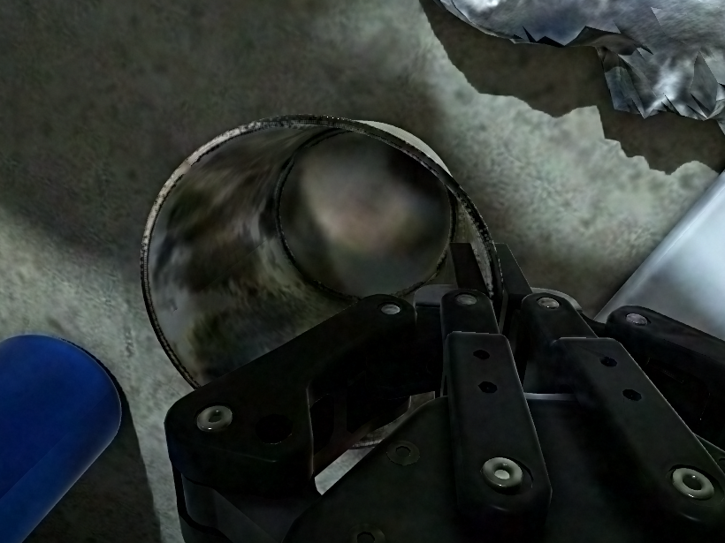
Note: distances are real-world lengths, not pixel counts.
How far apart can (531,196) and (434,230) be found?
5.6 centimetres

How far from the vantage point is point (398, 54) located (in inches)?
8.84

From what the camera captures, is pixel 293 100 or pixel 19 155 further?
pixel 19 155

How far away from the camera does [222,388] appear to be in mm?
91

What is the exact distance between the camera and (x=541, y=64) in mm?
216

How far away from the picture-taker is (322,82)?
0.235 metres

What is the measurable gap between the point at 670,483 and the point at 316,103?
0.685 feet

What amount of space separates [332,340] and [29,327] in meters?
0.295

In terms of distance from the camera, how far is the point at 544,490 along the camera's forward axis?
68 millimetres

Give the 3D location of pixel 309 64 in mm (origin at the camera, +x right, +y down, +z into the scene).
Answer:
(-23, -92, 233)

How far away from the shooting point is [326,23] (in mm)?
225

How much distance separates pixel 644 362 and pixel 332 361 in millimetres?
70

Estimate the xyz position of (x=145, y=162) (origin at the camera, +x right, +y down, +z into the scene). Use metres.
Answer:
(-0.109, -0.055, 0.267)

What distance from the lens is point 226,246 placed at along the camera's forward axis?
19.3 centimetres

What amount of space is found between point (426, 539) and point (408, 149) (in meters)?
0.087

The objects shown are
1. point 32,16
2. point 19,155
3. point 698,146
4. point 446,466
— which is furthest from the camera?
point 19,155

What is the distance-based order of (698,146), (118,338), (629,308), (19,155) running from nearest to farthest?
(629,308) < (698,146) < (19,155) < (118,338)

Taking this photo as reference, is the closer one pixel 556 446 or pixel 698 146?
pixel 556 446

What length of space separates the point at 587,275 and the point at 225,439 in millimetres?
214

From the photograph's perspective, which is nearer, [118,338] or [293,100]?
[293,100]

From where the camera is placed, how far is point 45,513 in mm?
284

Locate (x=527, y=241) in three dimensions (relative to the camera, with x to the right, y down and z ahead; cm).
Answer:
(7.9, -1.4, 24.9)

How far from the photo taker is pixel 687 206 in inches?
9.01
